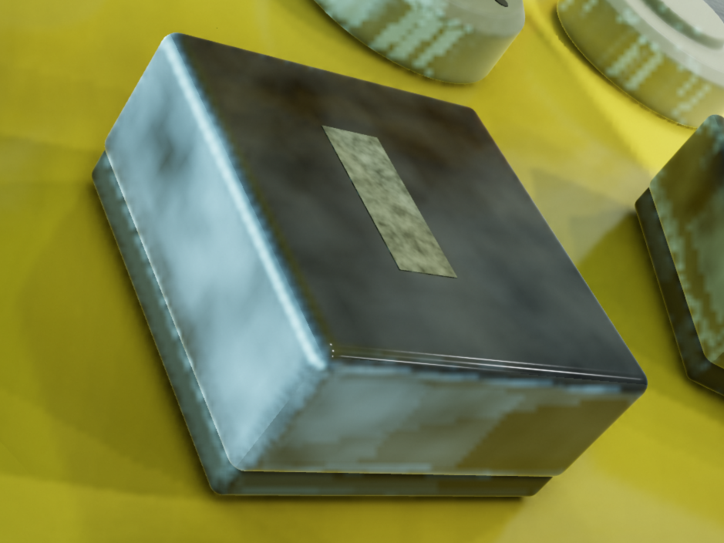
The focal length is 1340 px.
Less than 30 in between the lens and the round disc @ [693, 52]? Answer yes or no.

yes

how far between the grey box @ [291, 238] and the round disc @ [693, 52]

14.1 in

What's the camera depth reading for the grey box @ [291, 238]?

10.6 in

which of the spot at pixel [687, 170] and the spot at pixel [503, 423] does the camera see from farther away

the spot at pixel [687, 170]

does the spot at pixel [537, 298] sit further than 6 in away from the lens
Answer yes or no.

yes

